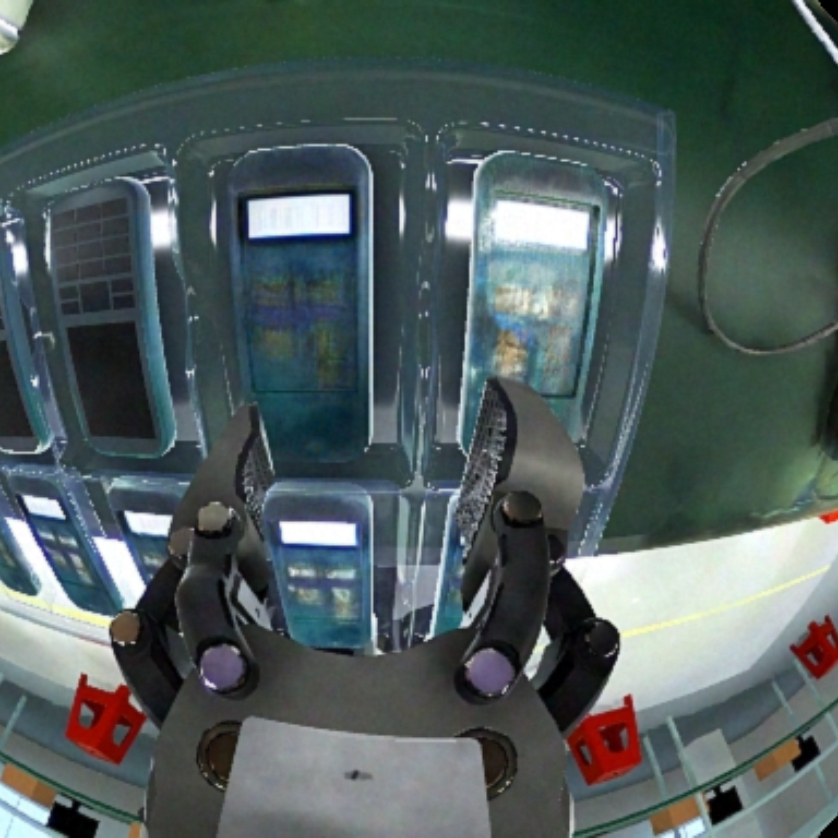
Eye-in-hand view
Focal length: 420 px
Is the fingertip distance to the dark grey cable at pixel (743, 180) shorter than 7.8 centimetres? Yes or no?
No
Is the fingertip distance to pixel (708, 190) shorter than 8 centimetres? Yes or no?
No
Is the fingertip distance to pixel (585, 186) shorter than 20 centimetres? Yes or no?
Yes
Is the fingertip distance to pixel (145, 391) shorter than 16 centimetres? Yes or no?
Yes
